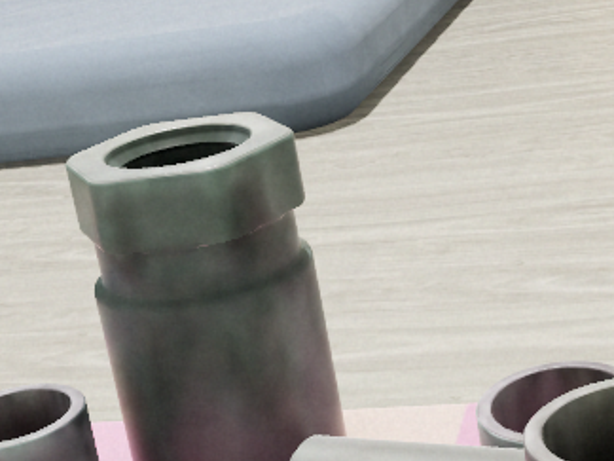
**In this image, is the grey hex threaded fitting at 232,427 over 340 mm away from the camera?**
no

**590 mm: is the spot at pixel 503,321 farther than that from the camera?**
yes

**Let me know whether the spot at pixel 476,448 is farther from the camera than 300 mm.**
no

**Find the distance between the spot at pixel 340,105 and the camera. Reply in plain English.**
About 1694 mm.

**How far is it from the spot at pixel 232,310 over to the grey hex threaded fitting at 232,427? Reply in plain English.**
Close to 17 mm.

